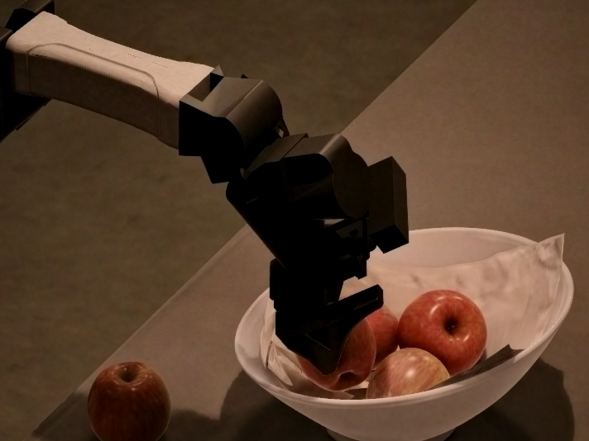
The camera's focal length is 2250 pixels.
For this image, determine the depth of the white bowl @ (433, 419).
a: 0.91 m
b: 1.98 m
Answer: b: 1.98 m
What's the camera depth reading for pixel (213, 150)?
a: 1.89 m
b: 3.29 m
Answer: a: 1.89 m
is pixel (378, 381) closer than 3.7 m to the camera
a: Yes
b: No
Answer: a: Yes
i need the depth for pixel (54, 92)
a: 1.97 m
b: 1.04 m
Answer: a: 1.97 m
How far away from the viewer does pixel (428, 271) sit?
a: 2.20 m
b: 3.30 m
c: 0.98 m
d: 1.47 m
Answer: a: 2.20 m
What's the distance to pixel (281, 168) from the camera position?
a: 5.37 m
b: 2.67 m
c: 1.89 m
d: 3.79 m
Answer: c: 1.89 m
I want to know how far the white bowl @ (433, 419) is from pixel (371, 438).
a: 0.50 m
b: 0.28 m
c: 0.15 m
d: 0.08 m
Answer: d: 0.08 m
